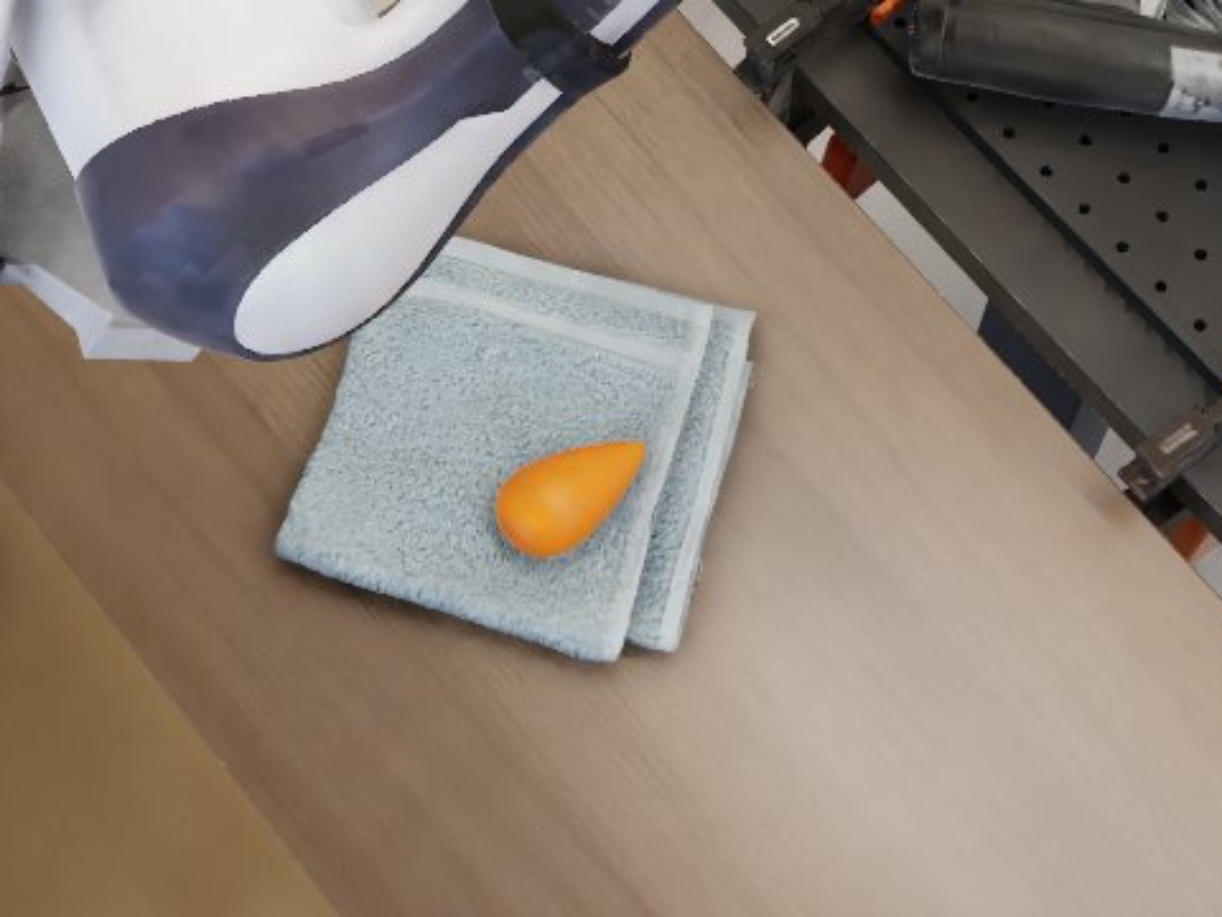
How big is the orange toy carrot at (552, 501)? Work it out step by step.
Real span: about 6.3 cm
Edges: (511, 543), (612, 443)
Apparent span = sqrt((612 - 511)^2 + (543 - 443)^2) = 142 px
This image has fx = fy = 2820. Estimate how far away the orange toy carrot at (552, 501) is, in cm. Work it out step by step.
Distance from the camera = focal length * real span / apparent span = 2820 * 6.3 / 142 = 125.1 cm
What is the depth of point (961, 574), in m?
1.248
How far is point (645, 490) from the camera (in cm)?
123.8
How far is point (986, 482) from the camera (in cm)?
126.4
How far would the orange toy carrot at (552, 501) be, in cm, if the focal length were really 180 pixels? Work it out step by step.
Distance from the camera = focal length * real span / apparent span = 180 * 6.3 / 142 = 8.0 cm
